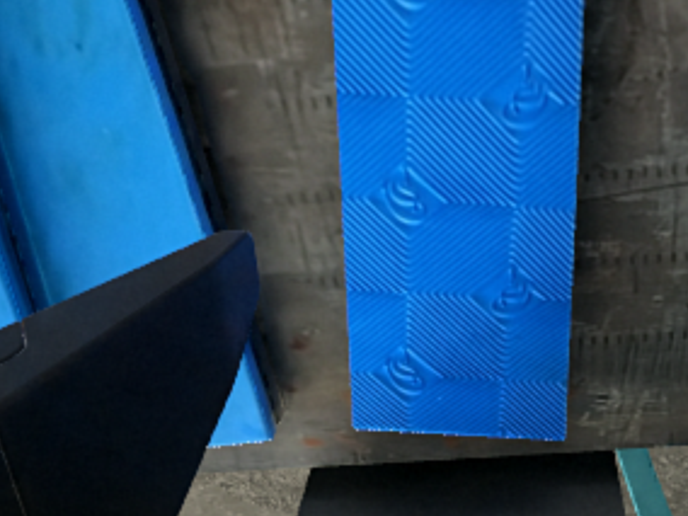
<question>How much distance separates the camera from point (519, 405)?</question>
<answer>28.1 centimetres</answer>
<question>Now find how far point (519, 405) is from point (461, 483).</question>
<answer>8.2 centimetres</answer>
<question>Compute the depth of point (420, 3) in camera coordinates.</question>
<answer>21.9 centimetres</answer>
<question>Looking at this photo, what's the depth of point (73, 509)?</question>
<answer>7.9 centimetres</answer>
<question>What's the range from the camera to point (461, 483)?</question>
<answer>34.9 centimetres</answer>
<question>What's the camera depth reading for point (352, 323)?</question>
<answer>27.6 centimetres</answer>
<question>Is distance camera to point (3, 211) smaller than 50 centimetres? True or false?</question>
<answer>true</answer>
<question>From this vantage point, how far off is point (592, 250)?</question>
<answer>27.2 centimetres</answer>
